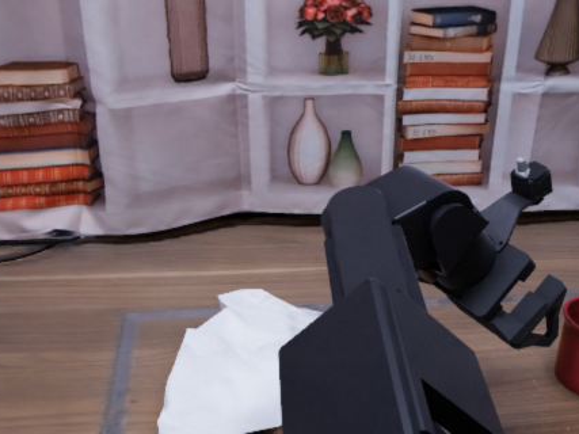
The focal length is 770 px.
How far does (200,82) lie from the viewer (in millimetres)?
1028

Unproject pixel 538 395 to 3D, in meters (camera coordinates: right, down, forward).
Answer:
(0.260, 0.186, 0.794)

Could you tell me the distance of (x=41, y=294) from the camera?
0.955m

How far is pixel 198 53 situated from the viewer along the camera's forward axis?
1.012m

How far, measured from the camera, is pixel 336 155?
1.094 meters

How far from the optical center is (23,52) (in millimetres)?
987

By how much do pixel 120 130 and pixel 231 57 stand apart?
178 mm

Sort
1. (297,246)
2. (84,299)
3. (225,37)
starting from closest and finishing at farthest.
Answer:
1. (84,299)
2. (225,37)
3. (297,246)

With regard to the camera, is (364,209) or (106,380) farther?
(106,380)

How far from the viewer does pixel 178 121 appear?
103.1 cm

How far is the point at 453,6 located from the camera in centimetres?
102.3

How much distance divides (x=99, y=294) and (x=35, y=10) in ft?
1.197

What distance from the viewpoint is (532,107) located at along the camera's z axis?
3.575ft

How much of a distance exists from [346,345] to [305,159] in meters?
0.696

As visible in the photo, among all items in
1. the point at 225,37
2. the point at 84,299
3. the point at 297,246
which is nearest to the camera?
the point at 84,299

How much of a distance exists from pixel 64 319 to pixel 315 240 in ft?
1.223

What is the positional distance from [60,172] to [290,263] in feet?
1.095

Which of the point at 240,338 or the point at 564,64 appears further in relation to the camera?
the point at 564,64

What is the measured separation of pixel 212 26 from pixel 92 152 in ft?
0.753

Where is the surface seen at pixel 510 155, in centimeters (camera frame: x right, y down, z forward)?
(32.4, -9.0, 111.7)

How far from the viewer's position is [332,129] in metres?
1.078

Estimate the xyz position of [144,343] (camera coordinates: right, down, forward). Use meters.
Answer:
(-0.163, 0.142, 0.864)
